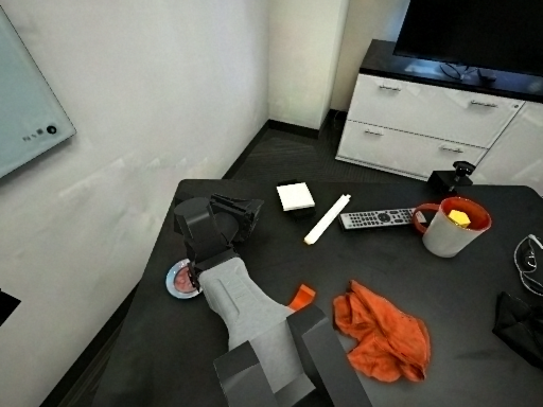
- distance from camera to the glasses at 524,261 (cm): 56.7
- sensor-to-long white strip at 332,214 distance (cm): 65.2
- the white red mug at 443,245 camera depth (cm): 54.8
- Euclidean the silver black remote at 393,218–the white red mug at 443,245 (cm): 11.5
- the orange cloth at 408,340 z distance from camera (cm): 42.1
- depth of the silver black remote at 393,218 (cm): 62.4
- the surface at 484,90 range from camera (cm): 147.1
